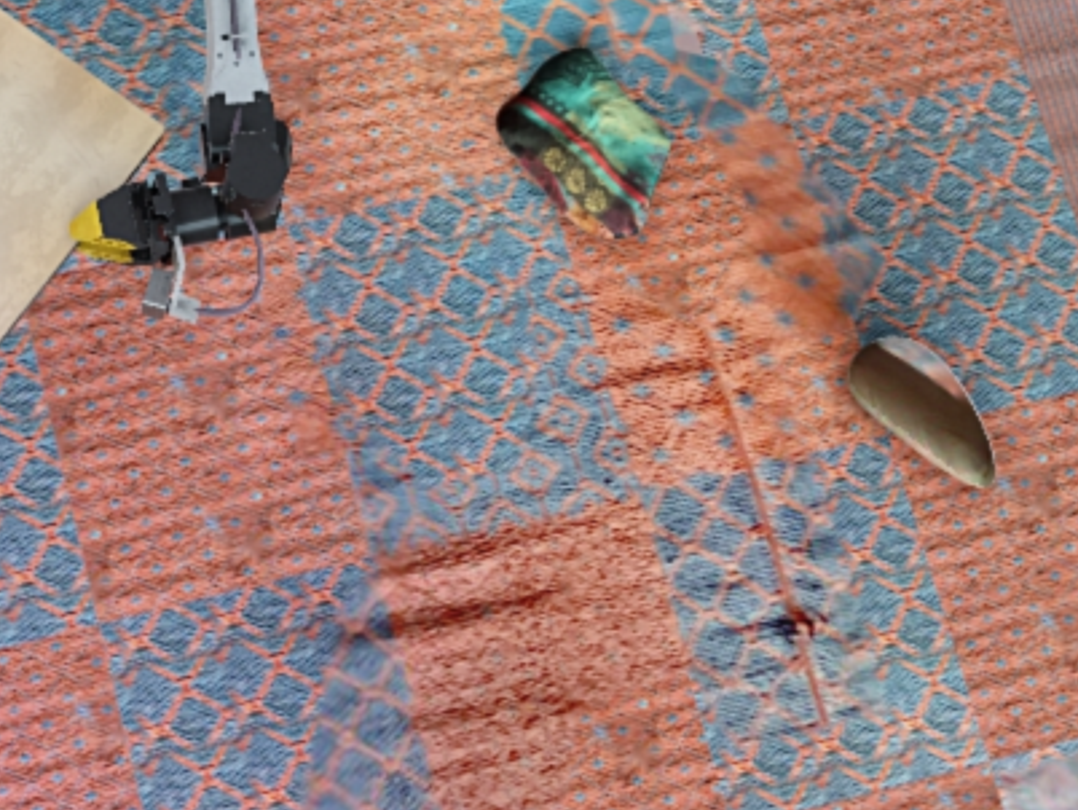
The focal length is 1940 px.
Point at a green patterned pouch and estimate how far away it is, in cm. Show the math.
Pixel: (612, 143)
Edges: (529, 80), (648, 209)
Span in pixels = sqrt((648 - 529)**2 + (209 - 80)**2) = 176 px
Actual span ~ 21.1 cm
Depth = focal length * actual span / span in pixels = 1940 * 21.1 / 176 = 232.6 cm
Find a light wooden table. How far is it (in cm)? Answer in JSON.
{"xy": [4, 148], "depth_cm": 190.4}
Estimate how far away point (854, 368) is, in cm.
227.2
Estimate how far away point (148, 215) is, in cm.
188.9
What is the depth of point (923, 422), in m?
2.248
